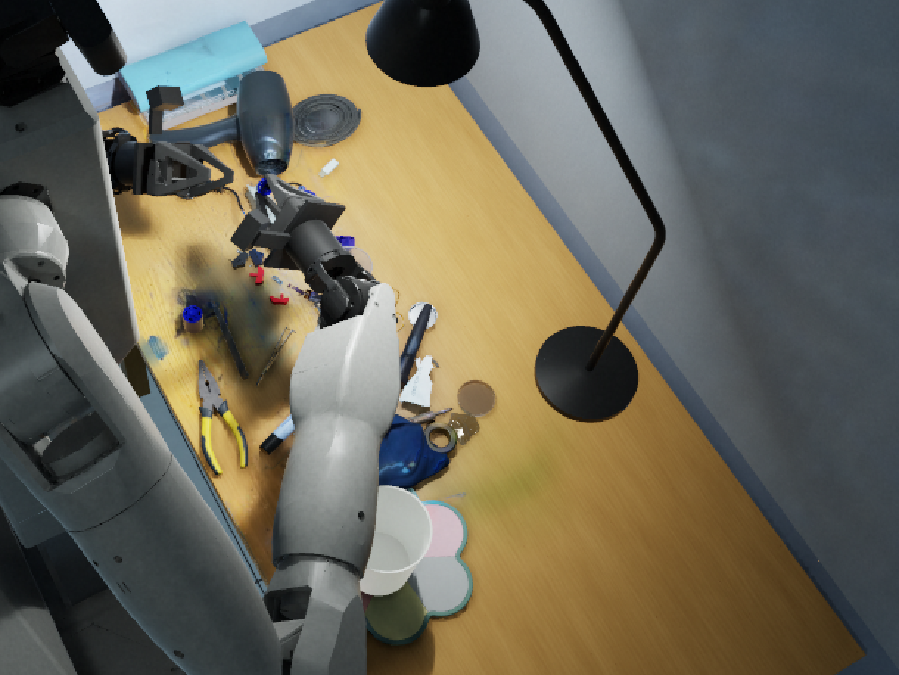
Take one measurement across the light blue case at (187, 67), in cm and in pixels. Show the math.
Actual size ≈ 21.3 cm
Edges: (128, 91), (257, 40)
Apparent size = √((257 - 128)² + (91 - 40)²) = 139 px
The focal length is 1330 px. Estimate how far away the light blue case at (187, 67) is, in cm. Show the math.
Distance = focal length · actual size / apparent size = 1330 · 21.3 / 139 = 203.8 cm
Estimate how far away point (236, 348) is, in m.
1.793
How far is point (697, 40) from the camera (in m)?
1.451
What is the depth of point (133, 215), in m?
1.899
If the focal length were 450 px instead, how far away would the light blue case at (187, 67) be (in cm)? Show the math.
Distance = focal length · actual size / apparent size = 450 · 21.3 / 139 = 69.0 cm
